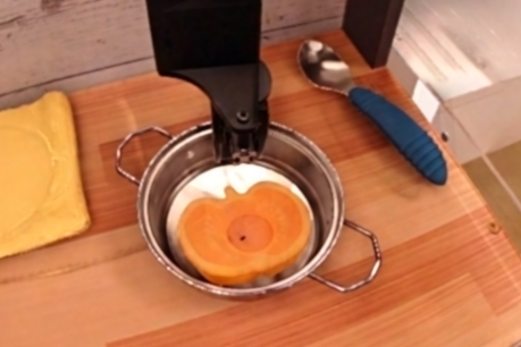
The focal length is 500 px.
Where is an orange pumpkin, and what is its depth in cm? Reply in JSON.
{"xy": [279, 231], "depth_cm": 22.0}
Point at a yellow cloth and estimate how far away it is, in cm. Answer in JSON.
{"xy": [11, 191], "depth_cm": 25.5}
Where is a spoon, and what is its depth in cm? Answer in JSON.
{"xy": [398, 132], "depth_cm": 28.4}
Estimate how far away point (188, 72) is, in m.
0.218
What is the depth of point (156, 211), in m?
0.249
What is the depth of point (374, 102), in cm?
30.1
